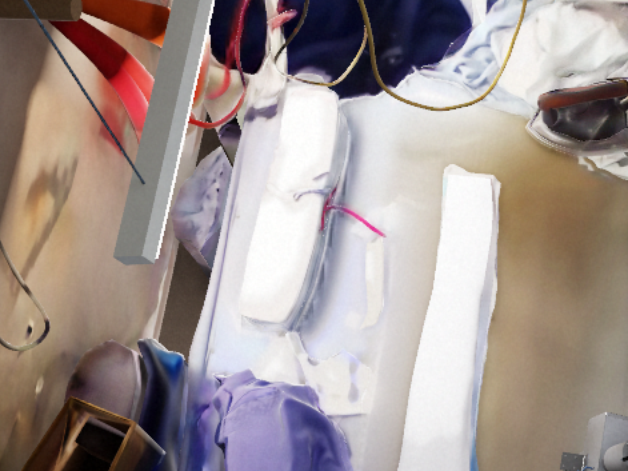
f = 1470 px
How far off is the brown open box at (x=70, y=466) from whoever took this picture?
2.48 m.
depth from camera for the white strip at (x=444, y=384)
2.52 m.
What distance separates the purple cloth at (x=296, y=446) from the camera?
2.43 m.
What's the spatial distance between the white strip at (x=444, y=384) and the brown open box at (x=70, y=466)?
0.64 m.
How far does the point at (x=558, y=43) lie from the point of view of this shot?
2.70 m.
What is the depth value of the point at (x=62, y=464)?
2.45 m.
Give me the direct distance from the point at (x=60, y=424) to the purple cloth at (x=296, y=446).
0.38 m.
